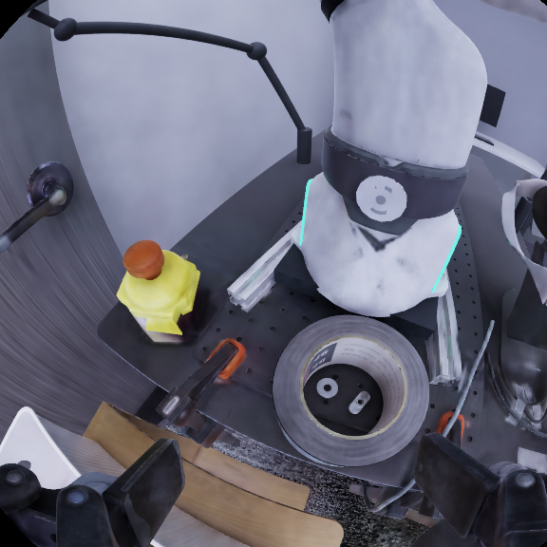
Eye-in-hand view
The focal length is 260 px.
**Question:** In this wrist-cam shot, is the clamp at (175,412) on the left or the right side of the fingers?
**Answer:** Left

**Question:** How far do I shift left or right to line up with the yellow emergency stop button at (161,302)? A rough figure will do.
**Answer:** Left by 12 centimeters

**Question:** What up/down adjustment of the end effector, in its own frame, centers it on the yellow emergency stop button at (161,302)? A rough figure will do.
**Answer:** Up by 6 centimeters

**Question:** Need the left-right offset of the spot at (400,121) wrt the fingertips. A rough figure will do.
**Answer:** Right by 6 centimeters

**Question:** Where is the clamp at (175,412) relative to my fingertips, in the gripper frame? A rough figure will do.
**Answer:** Left by 9 centimeters, down by 3 centimeters, forward by 9 centimeters

